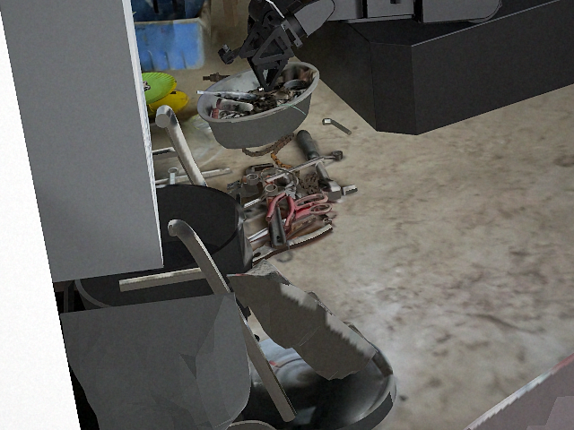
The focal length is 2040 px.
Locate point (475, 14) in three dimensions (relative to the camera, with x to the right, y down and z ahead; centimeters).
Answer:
(37.4, -39.7, 404.5)

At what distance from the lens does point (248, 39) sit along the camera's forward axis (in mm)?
4036

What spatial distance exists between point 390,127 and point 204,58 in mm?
604

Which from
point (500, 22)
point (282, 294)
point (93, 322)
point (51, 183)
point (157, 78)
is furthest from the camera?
point (157, 78)

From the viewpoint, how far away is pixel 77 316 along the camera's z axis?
2.810 meters

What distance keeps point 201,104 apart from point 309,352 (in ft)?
3.186

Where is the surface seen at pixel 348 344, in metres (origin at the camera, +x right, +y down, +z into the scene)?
(0.104, 0.220, 3.468)

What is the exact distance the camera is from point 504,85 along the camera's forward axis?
4217mm

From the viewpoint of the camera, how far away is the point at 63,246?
3145 millimetres

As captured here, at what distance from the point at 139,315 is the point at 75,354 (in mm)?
103

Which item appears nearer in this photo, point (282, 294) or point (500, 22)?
point (282, 294)

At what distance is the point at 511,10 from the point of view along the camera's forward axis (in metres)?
4.152

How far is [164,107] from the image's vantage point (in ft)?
11.616

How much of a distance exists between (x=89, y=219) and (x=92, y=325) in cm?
35.8

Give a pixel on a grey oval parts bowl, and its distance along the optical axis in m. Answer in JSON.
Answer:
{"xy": [267, 125], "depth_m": 4.230}

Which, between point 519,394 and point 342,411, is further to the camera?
point 342,411

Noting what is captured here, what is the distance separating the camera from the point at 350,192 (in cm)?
407.7

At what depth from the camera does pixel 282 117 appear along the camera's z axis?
4.238 m

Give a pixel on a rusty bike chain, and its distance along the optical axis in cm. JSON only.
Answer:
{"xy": [278, 146], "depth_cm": 425.0}
